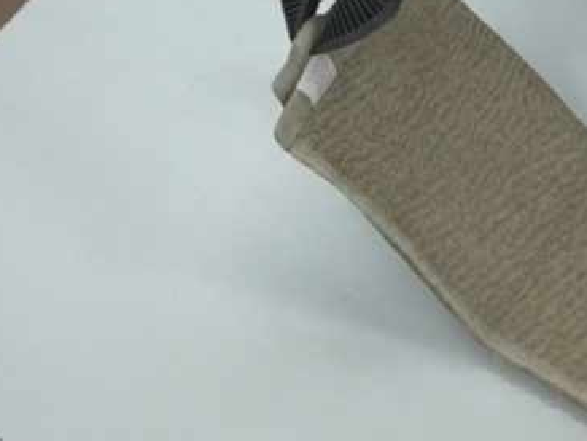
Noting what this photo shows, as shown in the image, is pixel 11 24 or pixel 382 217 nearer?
pixel 382 217

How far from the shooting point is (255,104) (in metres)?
1.063

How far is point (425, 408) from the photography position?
3.139ft

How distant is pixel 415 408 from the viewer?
957 mm

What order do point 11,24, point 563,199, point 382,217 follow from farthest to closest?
point 11,24 > point 563,199 > point 382,217

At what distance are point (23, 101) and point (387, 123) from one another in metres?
0.257

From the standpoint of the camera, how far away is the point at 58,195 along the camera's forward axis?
40.53 inches

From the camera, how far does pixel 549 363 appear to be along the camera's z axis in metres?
0.957

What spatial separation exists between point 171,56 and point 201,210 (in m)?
0.120

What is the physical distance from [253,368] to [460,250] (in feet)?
0.458

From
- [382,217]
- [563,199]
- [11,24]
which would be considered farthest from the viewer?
[11,24]

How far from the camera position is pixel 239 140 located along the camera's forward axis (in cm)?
104.9

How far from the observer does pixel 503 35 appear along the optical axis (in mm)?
1088

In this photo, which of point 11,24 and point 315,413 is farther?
point 11,24

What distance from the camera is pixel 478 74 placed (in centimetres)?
98.9

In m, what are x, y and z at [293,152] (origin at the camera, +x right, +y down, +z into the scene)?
(0.000, -0.038, 0.911)

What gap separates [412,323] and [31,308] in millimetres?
229

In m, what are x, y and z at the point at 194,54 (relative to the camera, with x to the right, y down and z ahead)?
(-0.065, -0.109, 1.082)

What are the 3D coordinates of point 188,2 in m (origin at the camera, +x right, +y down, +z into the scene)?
(-0.071, -0.147, 1.104)

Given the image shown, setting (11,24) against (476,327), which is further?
(11,24)

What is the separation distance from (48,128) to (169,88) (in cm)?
8.3

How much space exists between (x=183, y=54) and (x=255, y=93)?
5.7cm

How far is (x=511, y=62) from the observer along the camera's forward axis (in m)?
0.996
